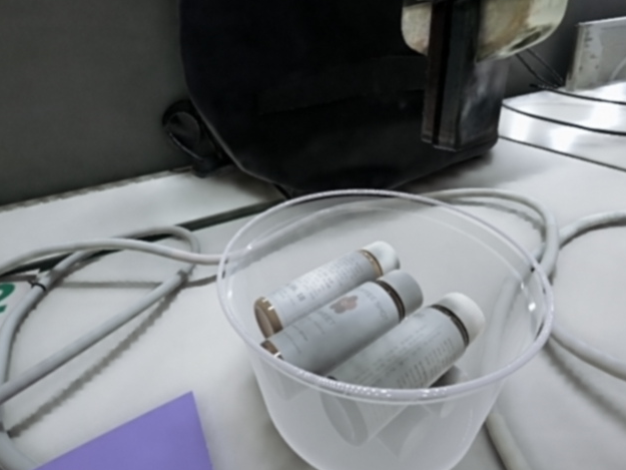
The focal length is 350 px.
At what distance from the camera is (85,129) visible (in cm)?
36.4

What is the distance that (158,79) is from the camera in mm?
372

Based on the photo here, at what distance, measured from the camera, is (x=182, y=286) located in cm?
24.0

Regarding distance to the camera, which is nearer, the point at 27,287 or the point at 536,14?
the point at 536,14

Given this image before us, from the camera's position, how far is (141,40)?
0.345 meters

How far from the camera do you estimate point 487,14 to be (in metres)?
0.080

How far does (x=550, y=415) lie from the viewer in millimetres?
165

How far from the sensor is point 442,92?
0.094 metres

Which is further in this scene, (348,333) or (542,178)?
(542,178)

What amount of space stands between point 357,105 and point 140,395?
255 mm

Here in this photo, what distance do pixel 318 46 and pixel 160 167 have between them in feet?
0.859

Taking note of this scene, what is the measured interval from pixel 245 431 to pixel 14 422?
112mm

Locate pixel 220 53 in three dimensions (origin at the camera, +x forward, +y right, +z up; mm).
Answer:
(307, -91, 176)

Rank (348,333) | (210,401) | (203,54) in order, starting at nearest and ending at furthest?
(348,333)
(210,401)
(203,54)

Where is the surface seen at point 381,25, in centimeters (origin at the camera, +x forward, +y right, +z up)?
(28.2, 5.5, 18.1)

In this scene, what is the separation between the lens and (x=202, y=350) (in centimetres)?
19.5

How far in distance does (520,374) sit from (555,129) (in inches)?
16.98
